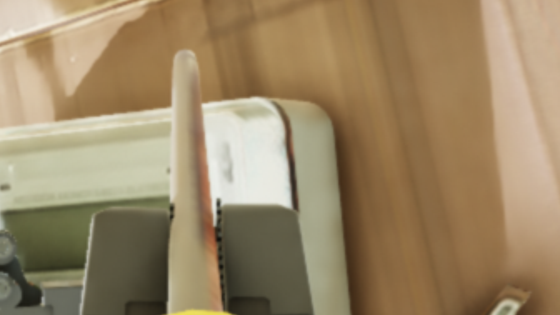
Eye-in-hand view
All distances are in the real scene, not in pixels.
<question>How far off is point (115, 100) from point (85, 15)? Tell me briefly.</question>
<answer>Estimated: 2.8 centimeters.</answer>
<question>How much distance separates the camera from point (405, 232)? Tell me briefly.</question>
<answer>Approximately 35.3 centimeters.</answer>
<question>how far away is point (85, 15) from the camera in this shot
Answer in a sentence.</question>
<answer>Its depth is about 38.5 centimeters.</answer>
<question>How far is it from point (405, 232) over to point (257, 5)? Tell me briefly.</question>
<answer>Just about 7.8 centimeters.</answer>
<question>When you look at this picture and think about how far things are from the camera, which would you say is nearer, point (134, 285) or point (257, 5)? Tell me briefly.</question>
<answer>Going with point (134, 285).</answer>
